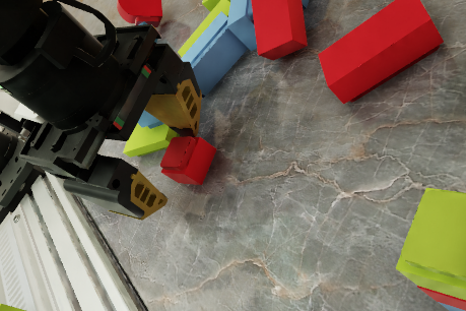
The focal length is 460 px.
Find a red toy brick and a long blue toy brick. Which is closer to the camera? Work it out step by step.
Red toy brick: at (281, 19), depth: about 32.7 cm
Long blue toy brick: at (222, 55), depth: about 38.5 cm
Depths: 32.7 < 38.5
Answer: red toy brick
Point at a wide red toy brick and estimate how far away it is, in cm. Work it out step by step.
Location: (396, 39)
Edge pixels: (361, 23), (394, 76)
Size in pixels = sqrt((394 - 361)^2 + (76 - 23)^2) = 62 px
Physical size: about 3.7 cm
Depth = focal length * physical size / size in pixels = 460 * 3.7 / 62 = 27.5 cm
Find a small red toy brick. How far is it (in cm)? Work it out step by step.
Location: (193, 151)
Edge pixels: (166, 150), (209, 168)
Size in pixels = sqrt((209 - 166)^2 + (168 - 150)^2) = 47 px
Physical size: about 3.6 cm
Depth = focal length * physical size / size in pixels = 460 * 3.6 / 47 = 35.2 cm
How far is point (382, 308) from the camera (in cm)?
21.7
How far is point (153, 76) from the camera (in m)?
0.286
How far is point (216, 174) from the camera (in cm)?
34.8
